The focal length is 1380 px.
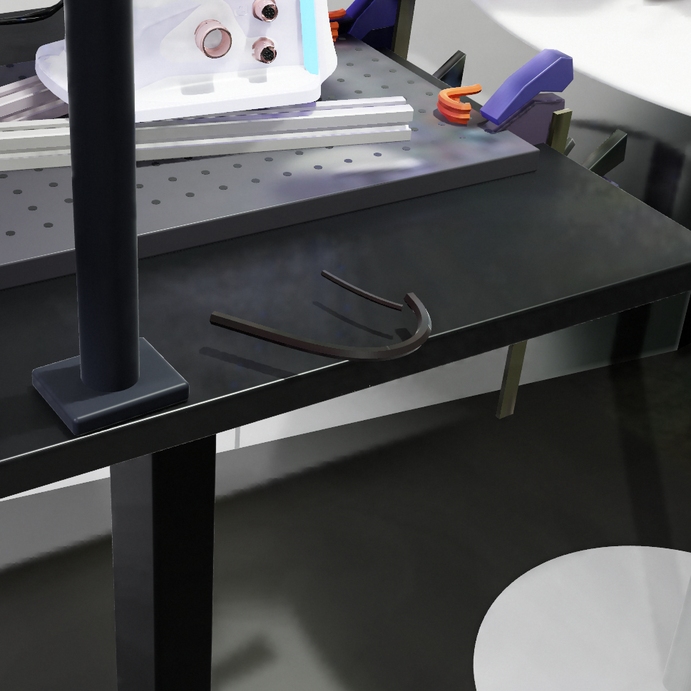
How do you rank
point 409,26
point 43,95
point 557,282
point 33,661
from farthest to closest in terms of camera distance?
point 33,661
point 409,26
point 43,95
point 557,282

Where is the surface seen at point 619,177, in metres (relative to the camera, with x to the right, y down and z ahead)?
(0.494, -0.302, 2.495)

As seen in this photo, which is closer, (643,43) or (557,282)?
(557,282)

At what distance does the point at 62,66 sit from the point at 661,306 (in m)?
1.938

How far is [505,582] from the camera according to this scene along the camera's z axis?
7.252 ft

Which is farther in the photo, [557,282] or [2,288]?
[557,282]

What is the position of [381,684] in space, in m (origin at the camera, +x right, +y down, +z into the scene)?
(0.053, 0.492, 2.013)

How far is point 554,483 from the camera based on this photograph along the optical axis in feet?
7.972

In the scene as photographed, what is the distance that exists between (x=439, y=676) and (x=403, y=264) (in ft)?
4.107

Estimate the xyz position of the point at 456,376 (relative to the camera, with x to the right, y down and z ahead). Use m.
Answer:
(0.208, 0.057, 2.588)

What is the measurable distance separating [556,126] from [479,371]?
1555 mm

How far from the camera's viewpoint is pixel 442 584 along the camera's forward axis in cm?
219.7

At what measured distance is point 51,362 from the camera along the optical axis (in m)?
0.788

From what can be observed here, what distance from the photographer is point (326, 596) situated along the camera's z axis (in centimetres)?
215.6

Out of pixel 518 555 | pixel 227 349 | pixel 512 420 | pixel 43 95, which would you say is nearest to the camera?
pixel 227 349

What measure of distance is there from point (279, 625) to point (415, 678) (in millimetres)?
224

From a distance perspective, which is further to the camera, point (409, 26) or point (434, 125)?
point (409, 26)

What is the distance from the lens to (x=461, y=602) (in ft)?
7.101

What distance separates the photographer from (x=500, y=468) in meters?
2.455

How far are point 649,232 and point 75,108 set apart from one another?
1.513 feet

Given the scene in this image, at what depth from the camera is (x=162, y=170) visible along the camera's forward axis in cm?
95.5

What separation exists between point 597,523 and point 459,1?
2.936 ft

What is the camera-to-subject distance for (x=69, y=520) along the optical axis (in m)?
2.262
